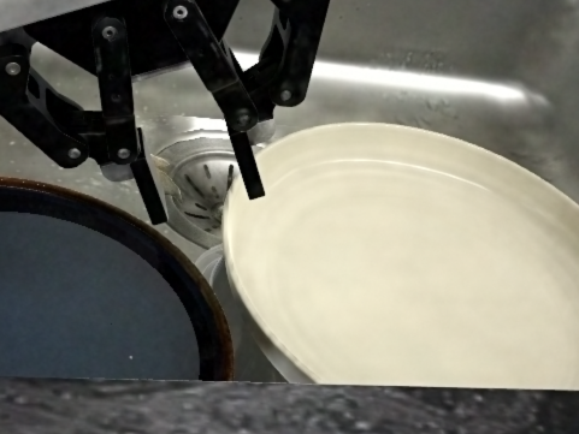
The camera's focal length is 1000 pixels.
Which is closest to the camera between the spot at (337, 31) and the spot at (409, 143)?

the spot at (409, 143)

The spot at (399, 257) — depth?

530 mm

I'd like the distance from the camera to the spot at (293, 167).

546 mm

